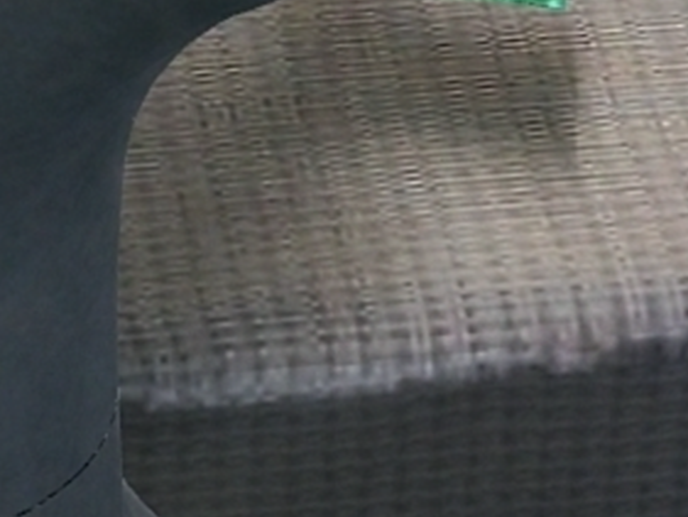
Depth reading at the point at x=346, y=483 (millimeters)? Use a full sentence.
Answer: From the viewpoint of this photo, the point at x=346, y=483 is 1111 mm away.
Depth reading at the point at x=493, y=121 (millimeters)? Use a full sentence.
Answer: The depth of the point at x=493, y=121 is 1177 mm.
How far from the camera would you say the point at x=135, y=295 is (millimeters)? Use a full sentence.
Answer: The photo places the point at x=135, y=295 at a depth of 1100 mm.
